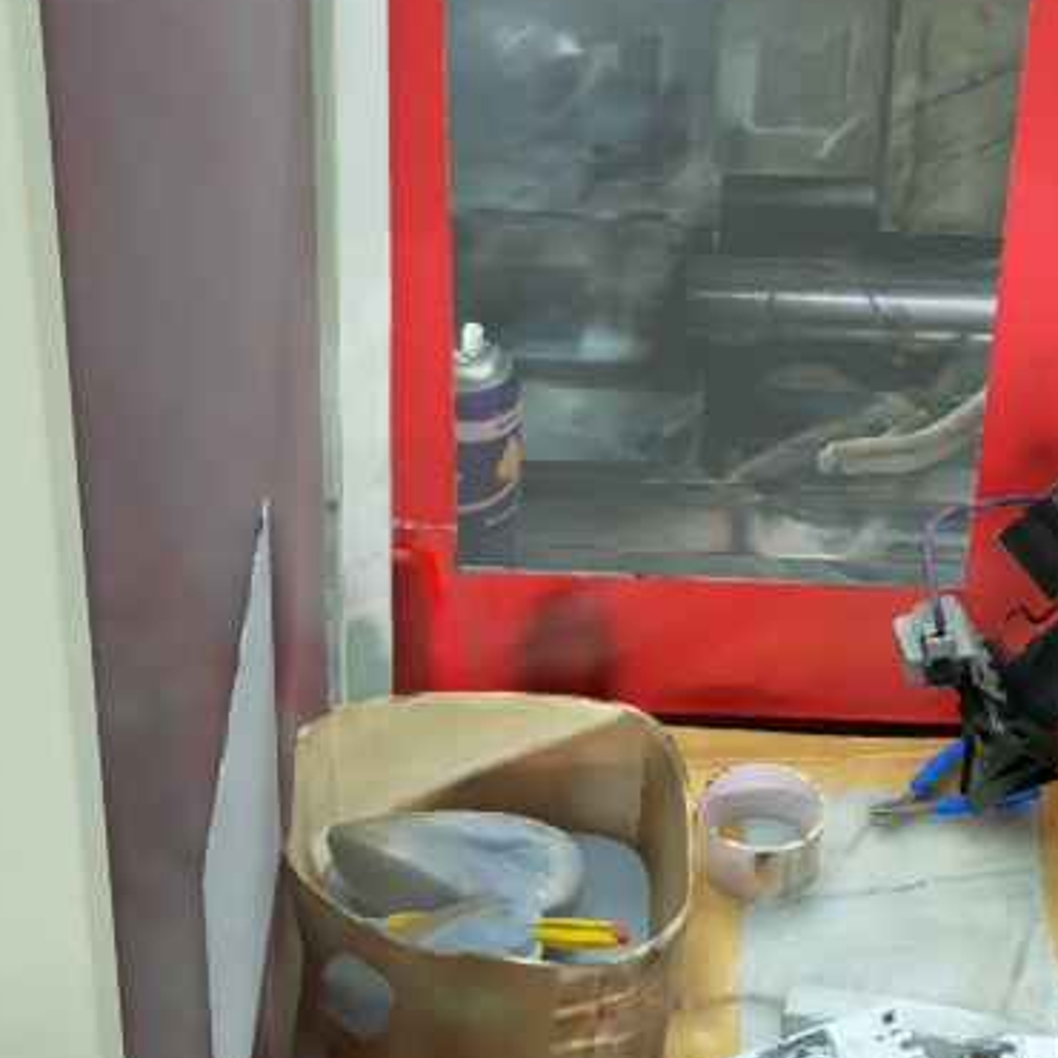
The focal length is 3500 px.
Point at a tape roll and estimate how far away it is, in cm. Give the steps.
Position in the image: (779, 873)
Edge pixels: (760, 763), (760, 903)
Size in the image = 903 - 763 = 140 px
True size ~ 10.1 cm
Distance from the camera = focal length * true size / size in the image = 3500 * 10.1 / 140 = 252.5 cm
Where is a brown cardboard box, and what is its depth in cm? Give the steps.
Position in the image: (579, 1042)
Edge pixels: (300, 935), (685, 935)
Size in the image = 685 - 300 = 385 px
True size ~ 23.8 cm
Distance from the camera = focal length * true size / size in the image = 3500 * 23.8 / 385 = 216.4 cm
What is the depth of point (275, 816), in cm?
204.7
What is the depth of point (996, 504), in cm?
237.8
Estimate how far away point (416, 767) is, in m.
2.260
